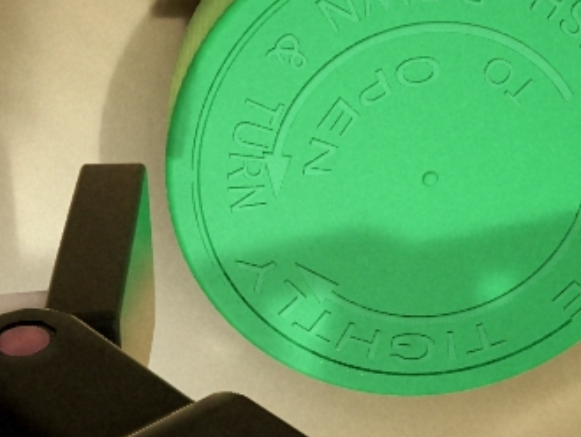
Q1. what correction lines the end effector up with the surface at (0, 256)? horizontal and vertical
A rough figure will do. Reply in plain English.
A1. You'd go 7 cm left and 2 cm down.

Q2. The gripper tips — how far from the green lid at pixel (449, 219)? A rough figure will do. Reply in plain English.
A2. Estimated at 1 cm.

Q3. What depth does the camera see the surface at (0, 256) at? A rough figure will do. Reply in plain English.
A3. Looks like 20 cm.

